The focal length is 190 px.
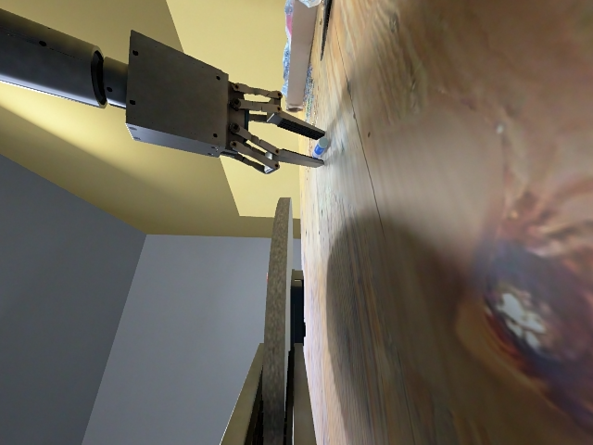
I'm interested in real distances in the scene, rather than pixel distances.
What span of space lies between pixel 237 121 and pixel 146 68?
0.277 feet

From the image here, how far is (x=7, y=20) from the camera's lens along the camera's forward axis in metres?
0.125

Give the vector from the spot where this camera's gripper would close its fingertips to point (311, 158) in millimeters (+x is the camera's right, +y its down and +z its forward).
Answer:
(31, -170, 175)

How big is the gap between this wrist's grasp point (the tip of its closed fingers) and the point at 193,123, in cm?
21.4

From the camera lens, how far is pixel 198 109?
0.615 feet

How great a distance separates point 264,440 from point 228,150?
22.7 centimetres

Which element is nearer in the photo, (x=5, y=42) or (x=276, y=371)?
(x=276, y=371)

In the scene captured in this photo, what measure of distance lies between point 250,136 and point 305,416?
9.34 inches

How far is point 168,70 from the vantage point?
0.174 m

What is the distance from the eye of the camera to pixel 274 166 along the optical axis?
0.238 m

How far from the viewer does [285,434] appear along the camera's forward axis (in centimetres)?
6.3

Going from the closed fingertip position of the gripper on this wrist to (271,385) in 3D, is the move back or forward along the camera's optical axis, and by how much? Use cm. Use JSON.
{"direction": "back", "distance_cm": 2.6}

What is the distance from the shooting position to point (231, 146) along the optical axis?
210 mm

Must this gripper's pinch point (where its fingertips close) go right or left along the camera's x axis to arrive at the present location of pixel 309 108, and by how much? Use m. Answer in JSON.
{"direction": "right", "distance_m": 0.037}

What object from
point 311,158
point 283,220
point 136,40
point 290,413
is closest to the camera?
point 290,413

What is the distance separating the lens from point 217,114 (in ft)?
0.646

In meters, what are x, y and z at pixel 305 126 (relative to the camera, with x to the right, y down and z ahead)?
(0.013, -0.137, 0.270)

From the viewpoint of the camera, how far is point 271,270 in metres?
0.091

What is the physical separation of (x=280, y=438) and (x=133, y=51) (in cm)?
28.0

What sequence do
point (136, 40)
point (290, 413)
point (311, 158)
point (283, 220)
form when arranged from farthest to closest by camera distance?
point (311, 158)
point (136, 40)
point (283, 220)
point (290, 413)

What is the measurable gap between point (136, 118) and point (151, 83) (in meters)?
0.035

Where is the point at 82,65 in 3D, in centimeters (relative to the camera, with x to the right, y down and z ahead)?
(-16.2, -11.9, 14.3)

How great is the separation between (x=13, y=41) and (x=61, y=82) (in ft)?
0.081

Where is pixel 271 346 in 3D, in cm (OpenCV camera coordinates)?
(-1.1, 5.1, 7.8)

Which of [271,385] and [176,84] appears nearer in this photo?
[271,385]

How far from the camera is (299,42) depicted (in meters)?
0.432

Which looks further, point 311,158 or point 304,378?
point 311,158
